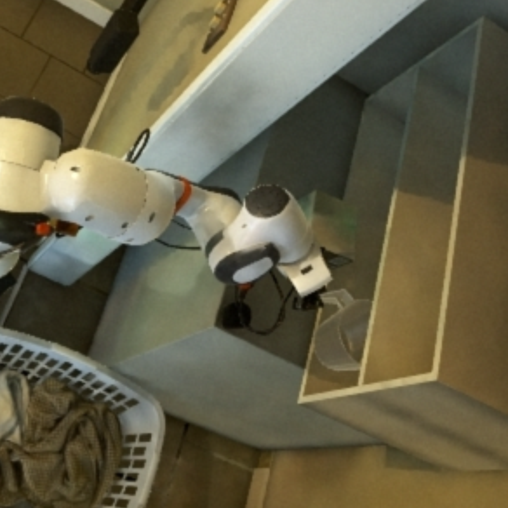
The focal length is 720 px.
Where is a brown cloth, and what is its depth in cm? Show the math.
Position in the image: (80, 460)
Opposite edges: (23, 438), (104, 492)
Apparent span = √((104 - 23)² + (492 - 438)²) = 97 px
Physical span ≈ 24.7 cm
Distance from the camera = focal length × physical span / apparent span = 720 × 24.7 / 97 = 183.3 cm
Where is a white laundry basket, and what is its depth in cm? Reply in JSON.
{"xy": [143, 411], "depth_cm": 187.2}
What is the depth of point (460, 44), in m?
1.500
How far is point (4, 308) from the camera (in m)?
1.992
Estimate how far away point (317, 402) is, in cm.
134.3
